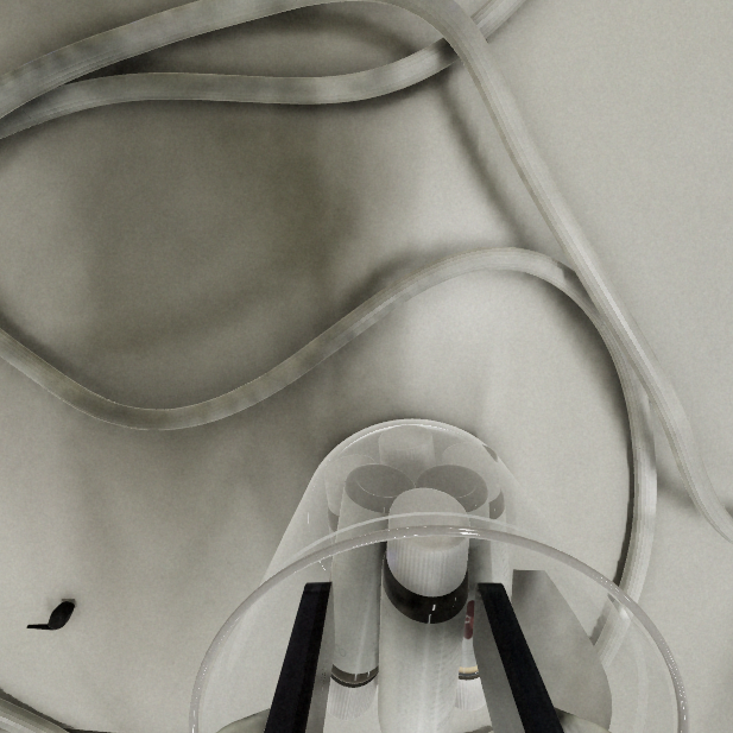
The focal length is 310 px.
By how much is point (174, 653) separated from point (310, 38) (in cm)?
28.7

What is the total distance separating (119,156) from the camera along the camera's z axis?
12.0cm

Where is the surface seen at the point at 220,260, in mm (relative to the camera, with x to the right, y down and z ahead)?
(-59, -45, 128)

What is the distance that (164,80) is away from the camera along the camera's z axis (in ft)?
0.345

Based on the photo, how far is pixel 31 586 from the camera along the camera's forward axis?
0.176 meters

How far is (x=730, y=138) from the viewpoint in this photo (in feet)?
0.335

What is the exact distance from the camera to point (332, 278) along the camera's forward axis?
0.126 metres

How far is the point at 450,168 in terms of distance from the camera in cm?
11.2

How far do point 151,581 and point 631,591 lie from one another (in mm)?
227

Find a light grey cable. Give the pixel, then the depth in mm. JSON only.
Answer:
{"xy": [33, 81], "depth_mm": 104}

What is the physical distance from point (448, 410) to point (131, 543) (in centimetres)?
16.5

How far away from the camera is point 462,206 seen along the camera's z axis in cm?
11.5

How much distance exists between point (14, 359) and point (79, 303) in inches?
1.20

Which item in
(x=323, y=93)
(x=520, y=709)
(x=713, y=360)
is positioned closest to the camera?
(x=520, y=709)

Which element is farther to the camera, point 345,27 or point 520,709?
point 345,27

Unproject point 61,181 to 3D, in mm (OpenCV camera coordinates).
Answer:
(-120, -75, 124)

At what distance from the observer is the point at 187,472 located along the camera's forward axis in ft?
0.505

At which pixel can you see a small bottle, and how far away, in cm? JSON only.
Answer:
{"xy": [418, 686], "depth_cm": 8.8}

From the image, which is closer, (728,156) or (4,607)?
(728,156)
